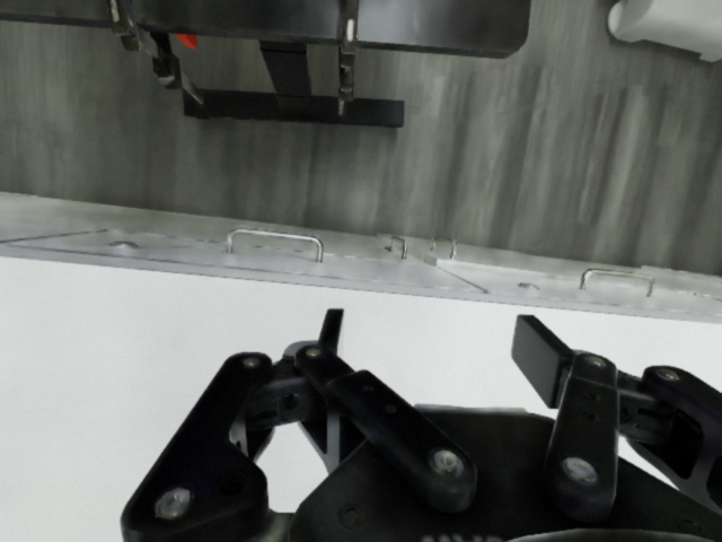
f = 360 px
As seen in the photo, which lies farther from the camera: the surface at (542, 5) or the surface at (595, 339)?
That would be the surface at (542, 5).

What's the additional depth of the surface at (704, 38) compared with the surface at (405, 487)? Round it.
It's 98 cm farther away.

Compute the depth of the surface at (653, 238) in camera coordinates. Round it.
Depth: 129 cm.

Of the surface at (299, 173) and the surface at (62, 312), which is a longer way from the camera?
Farther: the surface at (299, 173)

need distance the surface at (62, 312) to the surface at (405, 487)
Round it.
~31 cm

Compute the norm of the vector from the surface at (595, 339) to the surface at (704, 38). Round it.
Somewhere around 130 cm.

